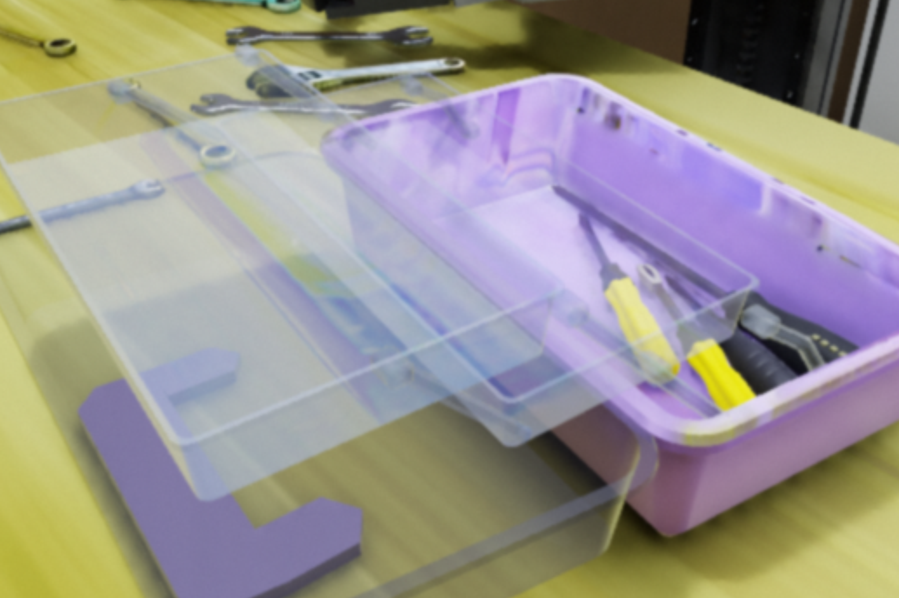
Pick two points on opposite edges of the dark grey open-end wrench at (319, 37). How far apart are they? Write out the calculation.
Actual size ≈ 15.0 cm
Edges: (238, 37), (432, 37)
Apparent size = 432 - 238 = 194 px
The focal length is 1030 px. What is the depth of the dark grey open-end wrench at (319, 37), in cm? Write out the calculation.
Distance = focal length × actual size / apparent size = 1030 × 15.0 / 194 = 79.6 cm
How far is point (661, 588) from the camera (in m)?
0.370
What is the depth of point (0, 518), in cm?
39.9
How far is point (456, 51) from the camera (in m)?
0.788
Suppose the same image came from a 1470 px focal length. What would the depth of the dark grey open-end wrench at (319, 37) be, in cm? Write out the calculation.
Distance = focal length × actual size / apparent size = 1470 × 15.0 / 194 = 113.7 cm
